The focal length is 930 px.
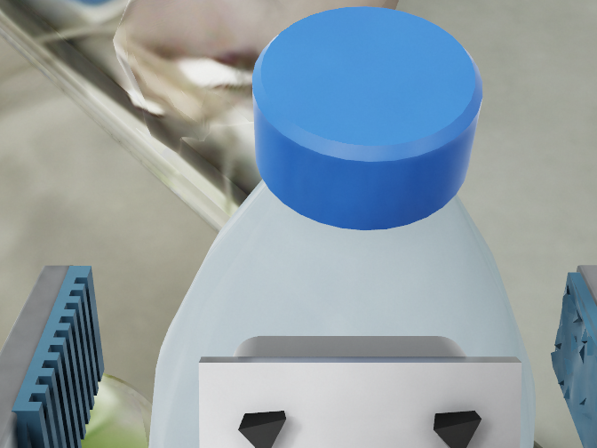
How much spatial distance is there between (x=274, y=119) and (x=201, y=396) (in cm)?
4.8

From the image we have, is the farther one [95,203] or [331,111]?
[95,203]

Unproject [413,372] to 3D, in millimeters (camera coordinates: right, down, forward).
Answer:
(10, 12, 78)

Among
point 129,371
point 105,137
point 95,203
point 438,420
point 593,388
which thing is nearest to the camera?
point 438,420

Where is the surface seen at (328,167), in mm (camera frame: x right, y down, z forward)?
(4, -7, 115)

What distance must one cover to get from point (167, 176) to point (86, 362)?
0.33 metres

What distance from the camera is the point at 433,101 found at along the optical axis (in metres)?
0.12

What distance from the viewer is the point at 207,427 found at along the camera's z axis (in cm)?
7.9

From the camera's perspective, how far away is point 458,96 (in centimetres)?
11.8

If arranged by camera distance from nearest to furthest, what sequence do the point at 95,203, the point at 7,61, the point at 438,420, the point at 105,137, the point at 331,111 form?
the point at 438,420 < the point at 331,111 < the point at 95,203 < the point at 105,137 < the point at 7,61

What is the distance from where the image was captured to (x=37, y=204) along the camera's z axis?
488 millimetres

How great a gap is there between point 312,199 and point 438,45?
0.089 ft

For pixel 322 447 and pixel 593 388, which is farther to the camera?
pixel 593 388

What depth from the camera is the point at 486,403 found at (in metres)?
0.08

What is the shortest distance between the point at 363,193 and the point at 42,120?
0.45 m

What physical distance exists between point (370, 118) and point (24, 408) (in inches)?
2.66

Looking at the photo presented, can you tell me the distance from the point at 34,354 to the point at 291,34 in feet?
0.22

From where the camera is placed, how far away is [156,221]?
48.1 cm

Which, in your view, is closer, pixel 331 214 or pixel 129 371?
pixel 331 214

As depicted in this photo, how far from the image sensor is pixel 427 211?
0.12 meters

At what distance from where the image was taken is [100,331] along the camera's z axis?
43.7 cm

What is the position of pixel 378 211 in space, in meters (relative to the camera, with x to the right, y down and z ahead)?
(0.010, -0.002, 0.120)

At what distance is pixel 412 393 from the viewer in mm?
78
